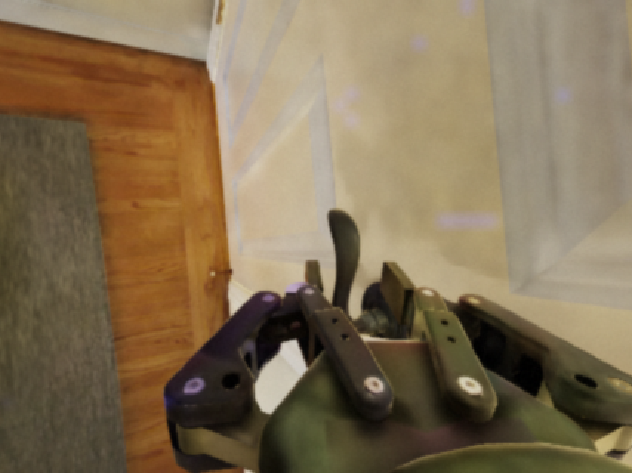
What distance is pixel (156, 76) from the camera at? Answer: The depth is 95.0 centimetres.
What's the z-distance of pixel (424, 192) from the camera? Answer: Somewhere near 19.5 centimetres.
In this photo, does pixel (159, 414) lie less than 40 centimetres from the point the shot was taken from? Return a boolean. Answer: False
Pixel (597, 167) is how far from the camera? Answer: Maybe 12.1 centimetres.
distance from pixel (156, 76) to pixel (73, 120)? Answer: They're about 32.1 centimetres apart.
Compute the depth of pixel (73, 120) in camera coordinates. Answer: I'd estimate 83.2 centimetres.
